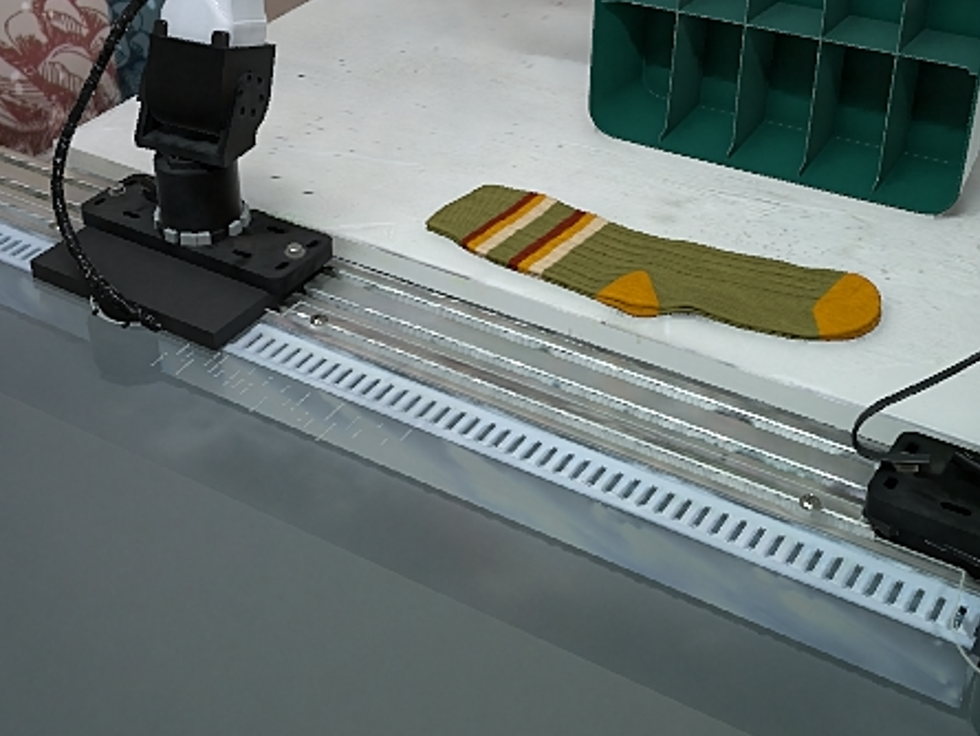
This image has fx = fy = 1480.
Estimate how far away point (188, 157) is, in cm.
105.7
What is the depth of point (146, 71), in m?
1.056
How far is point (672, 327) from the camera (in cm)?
100.5
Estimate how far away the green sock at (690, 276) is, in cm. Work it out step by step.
Actual span ≈ 32.7 cm
Endpoints: (436, 211), (871, 322)
Span in the image = √((871 - 436)² + (322 - 211)²) = 449 px
Distance = focal length × actual span / span in the image = 1480 × 32.7 / 449 = 107.8 cm
